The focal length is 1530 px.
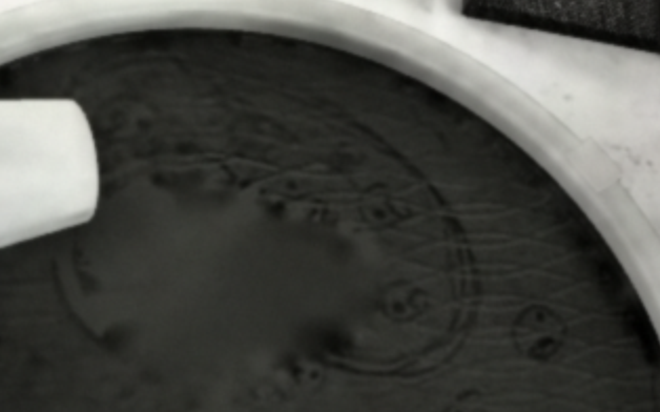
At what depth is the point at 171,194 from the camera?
45.5 centimetres

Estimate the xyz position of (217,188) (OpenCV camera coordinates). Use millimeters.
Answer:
(-34, -5, 459)

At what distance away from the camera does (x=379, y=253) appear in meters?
0.46

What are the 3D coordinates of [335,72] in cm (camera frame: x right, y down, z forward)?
(0.2, -4.2, 48.5)

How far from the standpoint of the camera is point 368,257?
45.9 centimetres

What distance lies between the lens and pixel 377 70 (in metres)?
0.49

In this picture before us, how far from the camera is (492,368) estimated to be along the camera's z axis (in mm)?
451

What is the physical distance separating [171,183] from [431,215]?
8.0cm

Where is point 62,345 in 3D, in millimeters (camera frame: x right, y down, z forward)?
(-74, 38, 429)

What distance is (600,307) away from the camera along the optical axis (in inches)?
18.35

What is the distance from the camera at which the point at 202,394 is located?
1.411 feet

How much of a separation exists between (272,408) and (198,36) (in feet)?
0.40

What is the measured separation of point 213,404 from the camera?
0.43m

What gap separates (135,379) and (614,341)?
14.3 centimetres

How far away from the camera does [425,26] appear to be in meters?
0.71
